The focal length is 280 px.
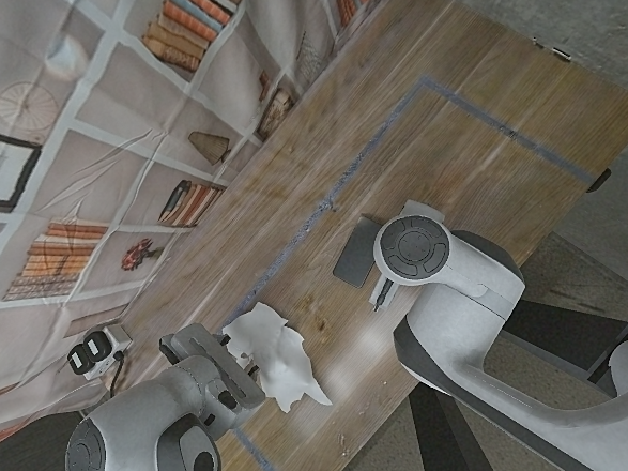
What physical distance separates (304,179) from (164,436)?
61.5 centimetres

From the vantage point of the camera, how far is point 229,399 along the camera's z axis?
0.44 meters

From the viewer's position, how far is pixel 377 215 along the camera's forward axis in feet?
2.39

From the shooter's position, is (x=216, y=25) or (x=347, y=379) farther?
(x=347, y=379)

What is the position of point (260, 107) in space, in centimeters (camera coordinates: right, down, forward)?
(-13.2, -32.6, 72.6)

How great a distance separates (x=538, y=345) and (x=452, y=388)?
0.74 metres

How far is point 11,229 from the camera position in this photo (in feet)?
1.55

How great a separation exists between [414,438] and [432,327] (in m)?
1.50

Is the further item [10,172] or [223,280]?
[223,280]

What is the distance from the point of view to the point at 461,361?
0.28 meters

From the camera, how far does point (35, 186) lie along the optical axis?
1.516 feet

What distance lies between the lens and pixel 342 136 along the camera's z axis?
77.7 cm

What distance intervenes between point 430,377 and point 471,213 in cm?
50.8

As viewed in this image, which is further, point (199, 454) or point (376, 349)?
point (376, 349)

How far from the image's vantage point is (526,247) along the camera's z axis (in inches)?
25.04

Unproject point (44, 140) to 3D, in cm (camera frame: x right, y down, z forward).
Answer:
(-39.4, -13.9, 43.6)

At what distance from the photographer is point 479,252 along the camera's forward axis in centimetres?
30.5
